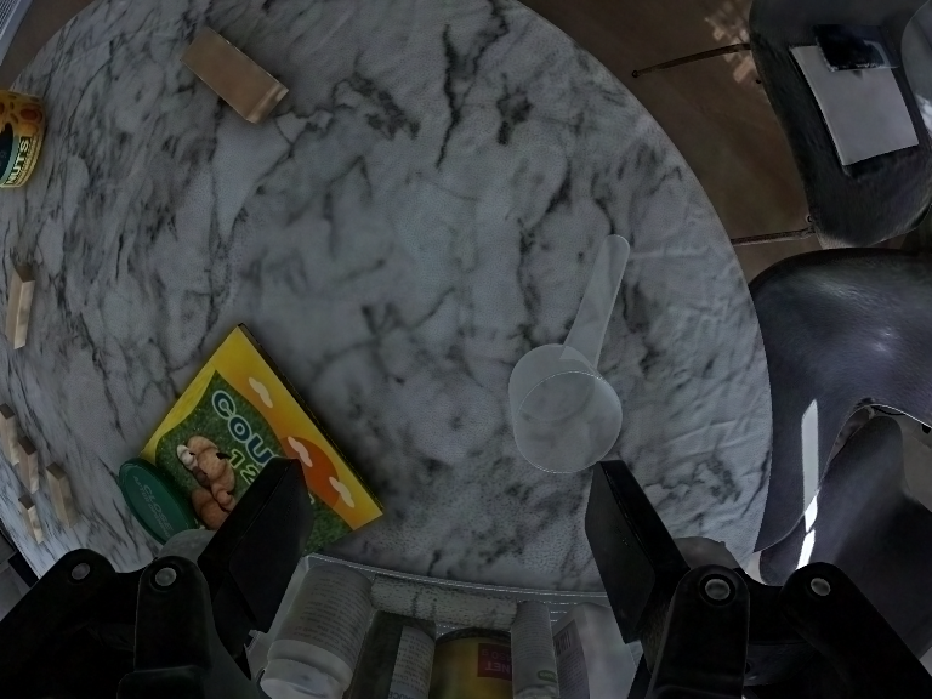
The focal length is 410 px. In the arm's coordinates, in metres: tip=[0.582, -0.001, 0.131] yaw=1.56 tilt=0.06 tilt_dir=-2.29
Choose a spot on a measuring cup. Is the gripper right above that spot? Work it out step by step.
Measuring cup: pixel (572, 370)
Where the gripper would land: (466, 354)
Offset right in the image ~ 0.044 m
Offset up in the image ~ 0.007 m, after correcting for the viewing angle (in raw pixels, the point is below the landing spot)
Image right, in the arm's axes = (cos(yaw), sin(yaw)) = (cos(1.56), sin(1.56)) = (0.011, 1.000)
Image up, in the arm's axes = (-sin(yaw), cos(yaw)) = (-1.000, 0.011)
Move = offset right * image right + offset up * image up = 0.044 * (0.011, 1.000) + 0.007 * (-1.000, 0.011) = (-0.007, 0.044) m
New position = tip + move = (0.582, -0.001) + (-0.007, 0.044) = (0.575, 0.043) m
Distance to move = sqrt((-0.007)**2 + 0.044**2) = 0.045 m
Lined up (within 0.02 m)? 0.045 >= 0.02, so no
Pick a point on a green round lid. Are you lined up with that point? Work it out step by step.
Green round lid: pixel (152, 484)
Where the gripper would land: (466, 354)
Offset right in the image ~ -0.234 m
Offset up in the image ~ -0.102 m
Image right, in the arm's axes = (cos(yaw), sin(yaw)) = (cos(1.56), sin(1.56)) = (0.011, 1.000)
Image up, in the arm's axes = (-sin(yaw), cos(yaw)) = (-1.000, 0.011)
Move = offset right * image right + offset up * image up = -0.234 * (0.011, 1.000) + (-0.102) * (-1.000, 0.011) = (0.099, -0.235) m
New position = tip + move = (0.582, -0.001) + (0.099, -0.235) = (0.681, -0.236) m
Distance to move = sqrt(0.099**2 + (-0.235)**2) = 0.255 m
Lined up (within 0.02 m)? 0.255 >= 0.02, so no
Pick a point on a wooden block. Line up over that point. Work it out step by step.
Wooden block: pixel (205, 62)
Where the gripper would land: (466, 354)
Offset right in the image ~ -0.142 m
Offset up in the image ~ 0.168 m
Image right, in the arm's axes = (cos(yaw), sin(yaw)) = (cos(1.56), sin(1.56)) = (0.011, 1.000)
Image up, in the arm's axes = (-sin(yaw), cos(yaw)) = (-1.000, 0.011)
Move = offset right * image right + offset up * image up = -0.142 * (0.011, 1.000) + 0.168 * (-1.000, 0.011) = (-0.170, -0.140) m
New position = tip + move = (0.582, -0.001) + (-0.170, -0.140) = (0.412, -0.141) m
Distance to move = sqrt((-0.170)**2 + (-0.140)**2) = 0.220 m
Lined up before moving (within 0.02 m)? 0.220 >= 0.02, so no
